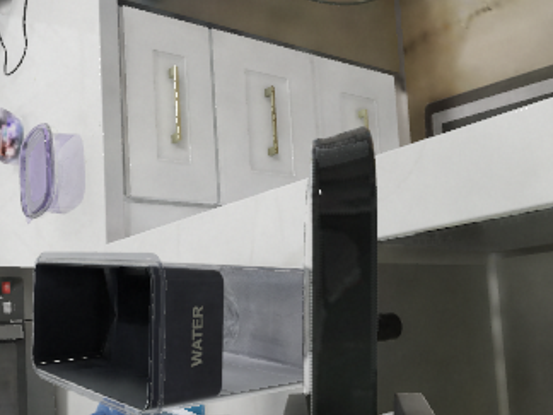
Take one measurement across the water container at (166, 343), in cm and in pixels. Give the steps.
Actual size ≈ 11.9 cm
Opposite edges: (165, 411), (168, 261)
Size in the image = √((168 − 165)² + (411 − 261)²) = 150 px
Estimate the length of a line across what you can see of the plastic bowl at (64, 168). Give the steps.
Actual size ≈ 15.3 cm
Opposite edges: (61, 213), (70, 133)
Size in the image = √((70 − 61)² + (213 − 133)²) = 81 px
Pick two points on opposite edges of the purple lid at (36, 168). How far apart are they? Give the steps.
Actual size ≈ 17.5 cm
Opposite edges: (36, 126), (36, 218)
Size in the image = 218 − 126 = 92 px
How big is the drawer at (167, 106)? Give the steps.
Actual size ≈ 37.0 cm
Opposite edges: (164, 17), (171, 201)
Size in the image = √((171 − 164)² + (201 − 17)²) = 184 px
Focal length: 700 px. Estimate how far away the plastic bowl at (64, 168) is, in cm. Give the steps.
Distance = focal length × actual size ÷ size in the image = 700 × 15.3 ÷ 81 = 132.2 cm
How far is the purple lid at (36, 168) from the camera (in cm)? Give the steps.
Distance = focal length × actual size ÷ size in the image = 700 × 17.5 ÷ 92 = 133.2 cm
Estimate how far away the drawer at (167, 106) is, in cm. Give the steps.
Distance = focal length × actual size ÷ size in the image = 700 × 37.0 ÷ 184 = 140.8 cm
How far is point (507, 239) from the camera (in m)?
0.762
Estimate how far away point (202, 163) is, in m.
1.391
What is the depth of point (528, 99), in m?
1.636
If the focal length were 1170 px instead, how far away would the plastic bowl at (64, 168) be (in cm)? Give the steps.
Distance = focal length × actual size ÷ size in the image = 1170 × 15.3 ÷ 81 = 221.0 cm
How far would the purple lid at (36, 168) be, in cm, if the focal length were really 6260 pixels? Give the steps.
Distance = focal length × actual size ÷ size in the image = 6260 × 17.5 ÷ 92 = 1190.8 cm
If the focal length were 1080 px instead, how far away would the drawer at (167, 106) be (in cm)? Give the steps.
Distance = focal length × actual size ÷ size in the image = 1080 × 37.0 ÷ 184 = 217.2 cm
